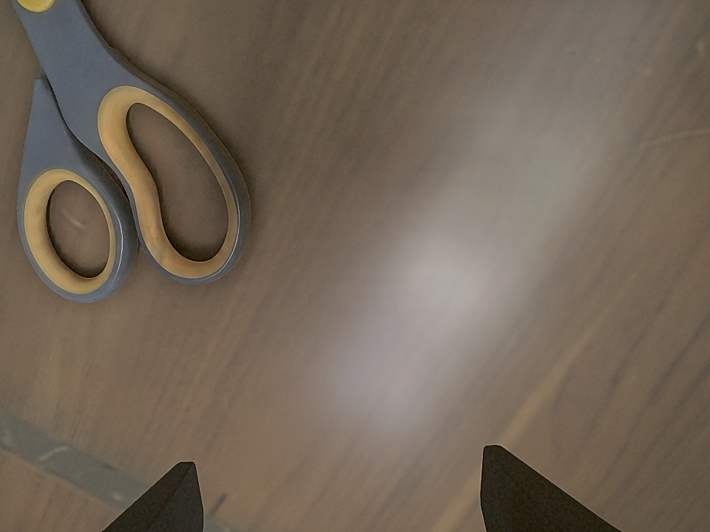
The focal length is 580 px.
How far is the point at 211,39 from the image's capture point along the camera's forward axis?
19.1 centimetres

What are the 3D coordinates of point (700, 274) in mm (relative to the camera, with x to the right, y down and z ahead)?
(116, 3, 201)

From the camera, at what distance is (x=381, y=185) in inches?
7.87

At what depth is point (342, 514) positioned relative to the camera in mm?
237

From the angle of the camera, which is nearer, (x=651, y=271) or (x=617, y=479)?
(x=651, y=271)

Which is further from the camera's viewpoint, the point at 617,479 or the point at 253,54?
the point at 617,479

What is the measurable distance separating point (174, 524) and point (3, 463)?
0.200 m

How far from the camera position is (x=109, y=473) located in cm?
24.0

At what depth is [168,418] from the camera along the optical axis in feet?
0.757

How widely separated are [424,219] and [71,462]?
17.8 centimetres

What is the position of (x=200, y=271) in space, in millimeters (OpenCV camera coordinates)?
(-53, 2, 199)

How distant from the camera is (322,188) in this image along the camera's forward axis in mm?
201

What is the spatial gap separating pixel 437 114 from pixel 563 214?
0.054 metres

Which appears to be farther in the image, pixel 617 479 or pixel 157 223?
pixel 617 479

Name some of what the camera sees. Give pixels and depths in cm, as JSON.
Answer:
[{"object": "scissors", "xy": [101, 77], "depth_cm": 18.4}]

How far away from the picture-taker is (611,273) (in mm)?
203

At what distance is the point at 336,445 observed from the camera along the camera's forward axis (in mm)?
229

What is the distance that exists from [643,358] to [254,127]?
15.8 cm
